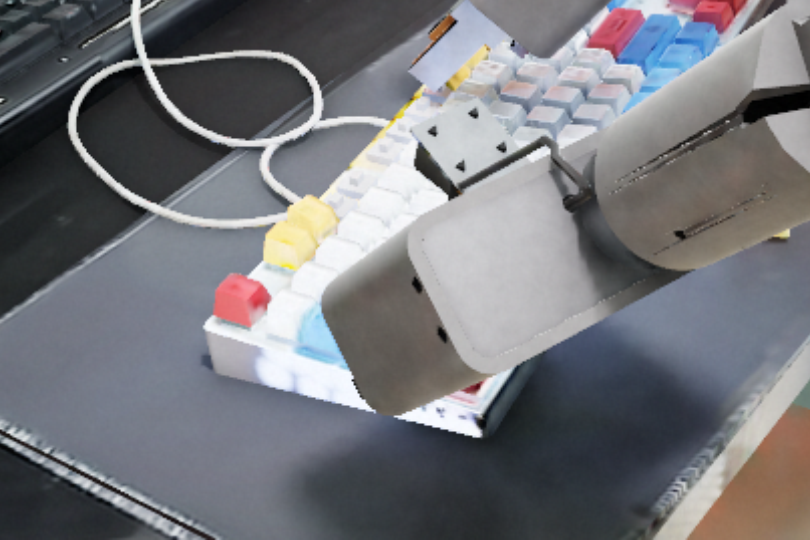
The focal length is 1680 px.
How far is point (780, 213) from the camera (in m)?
0.39
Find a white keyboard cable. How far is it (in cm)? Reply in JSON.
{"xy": [137, 41], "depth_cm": 84.7}
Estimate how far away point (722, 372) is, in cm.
62.1
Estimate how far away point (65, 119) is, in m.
0.83
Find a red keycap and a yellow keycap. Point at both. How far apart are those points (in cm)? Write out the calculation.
Red keycap: at (236, 300), depth ≈ 63.1 cm
Yellow keycap: at (284, 247), depth ≈ 65.9 cm
Difference in the image plane ≈ 2.3 cm
Depth difference = 65.9 - 63.1 = 2.8 cm
Straight-line distance = √(difference in the image plane² + depth difference²) = √(2.3² + 2.8²) = 3.6 cm
